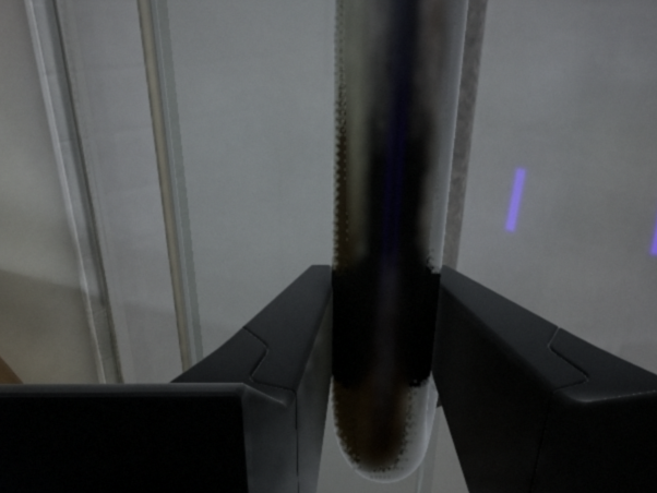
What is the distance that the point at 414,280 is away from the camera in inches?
3.42

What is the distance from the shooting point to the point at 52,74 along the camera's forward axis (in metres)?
0.905

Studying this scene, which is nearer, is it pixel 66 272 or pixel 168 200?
pixel 168 200

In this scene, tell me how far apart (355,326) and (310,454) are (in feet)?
0.075

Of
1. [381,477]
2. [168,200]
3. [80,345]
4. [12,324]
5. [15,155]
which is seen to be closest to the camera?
[381,477]

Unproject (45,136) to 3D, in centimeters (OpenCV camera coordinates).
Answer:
(-48.2, -18.7, 94.7)

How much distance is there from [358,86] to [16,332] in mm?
1105

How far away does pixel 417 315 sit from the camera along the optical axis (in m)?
0.090

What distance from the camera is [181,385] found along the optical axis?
0.124ft

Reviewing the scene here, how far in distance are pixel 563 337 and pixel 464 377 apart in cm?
1.8

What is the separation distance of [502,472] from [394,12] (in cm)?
6.2

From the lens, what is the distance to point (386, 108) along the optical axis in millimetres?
76

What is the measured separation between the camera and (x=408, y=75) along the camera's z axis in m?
0.074

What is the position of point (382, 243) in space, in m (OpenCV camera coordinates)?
(0.008, 0.000, 0.084)

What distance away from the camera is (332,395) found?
0.341 feet

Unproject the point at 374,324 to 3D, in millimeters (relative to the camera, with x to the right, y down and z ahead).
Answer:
(8, 13, 90)

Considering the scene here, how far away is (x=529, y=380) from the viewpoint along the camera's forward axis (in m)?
0.065

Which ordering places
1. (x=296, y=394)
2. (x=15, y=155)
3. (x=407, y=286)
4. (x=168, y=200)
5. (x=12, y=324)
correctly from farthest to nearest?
(x=12, y=324) → (x=15, y=155) → (x=168, y=200) → (x=407, y=286) → (x=296, y=394)

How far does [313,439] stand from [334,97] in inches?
1.95

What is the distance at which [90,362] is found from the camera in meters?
1.136

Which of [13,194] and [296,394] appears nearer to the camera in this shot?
[296,394]

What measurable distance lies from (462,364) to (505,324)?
1.2 cm

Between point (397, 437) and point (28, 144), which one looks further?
point (28, 144)
